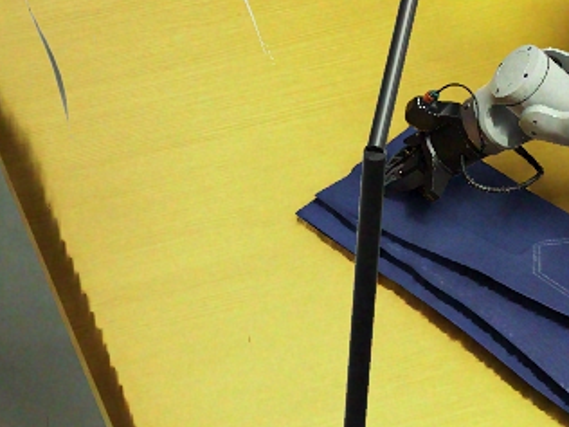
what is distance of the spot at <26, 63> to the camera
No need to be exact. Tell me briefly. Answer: That's 15 ft.
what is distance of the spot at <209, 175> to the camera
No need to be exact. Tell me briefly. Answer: That's 15 ft.
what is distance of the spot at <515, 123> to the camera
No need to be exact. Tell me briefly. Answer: That's 14 ft.
